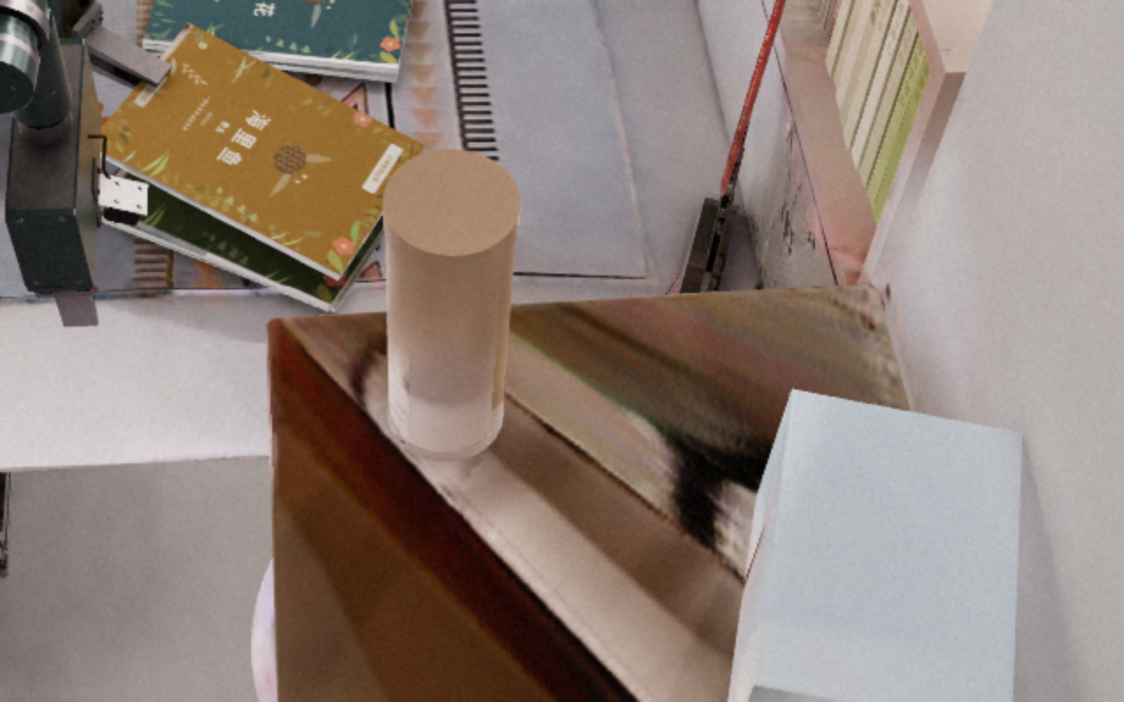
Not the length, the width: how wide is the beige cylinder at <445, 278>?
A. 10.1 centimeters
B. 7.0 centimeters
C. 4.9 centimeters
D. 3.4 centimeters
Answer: B. 7.0 centimeters
